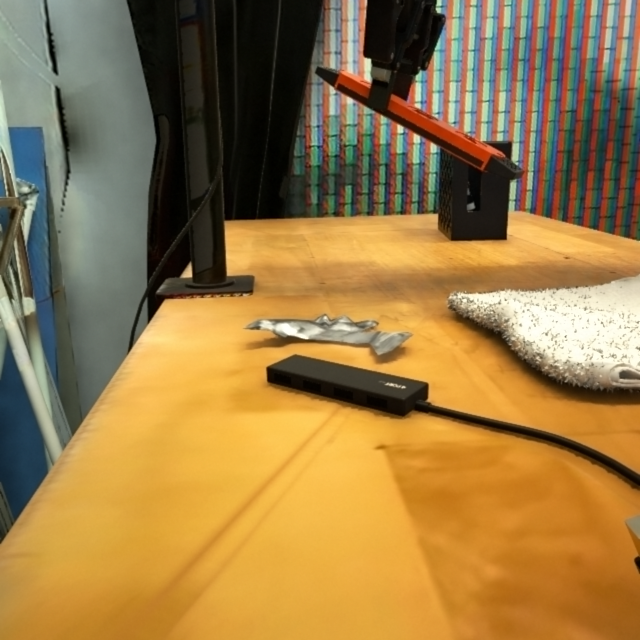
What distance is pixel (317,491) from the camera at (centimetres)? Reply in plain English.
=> I'd estimate 25.6 centimetres.
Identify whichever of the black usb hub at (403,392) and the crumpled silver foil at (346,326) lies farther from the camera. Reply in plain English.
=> The crumpled silver foil sits farther back.
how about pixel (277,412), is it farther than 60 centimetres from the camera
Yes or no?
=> No.
